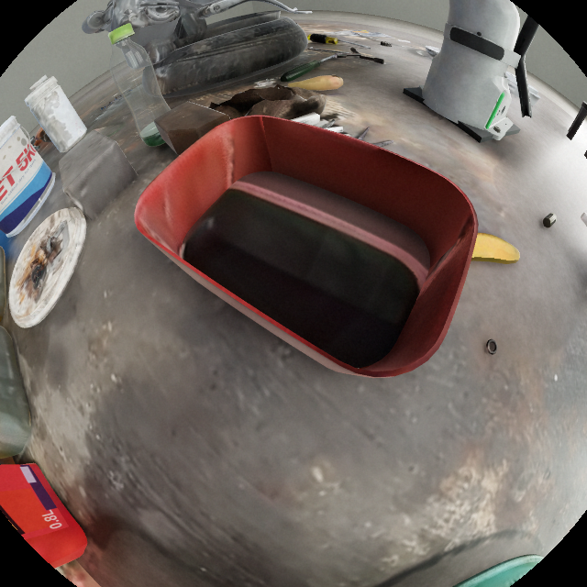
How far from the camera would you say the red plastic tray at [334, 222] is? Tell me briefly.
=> Around 6.8 inches.
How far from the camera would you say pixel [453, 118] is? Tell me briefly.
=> Around 10.6 inches.
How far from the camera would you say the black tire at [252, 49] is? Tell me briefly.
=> Around 11.7 inches.
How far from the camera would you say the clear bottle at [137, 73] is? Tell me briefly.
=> Around 7.0 inches.
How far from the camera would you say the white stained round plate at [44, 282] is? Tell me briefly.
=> Around 8.2 inches.
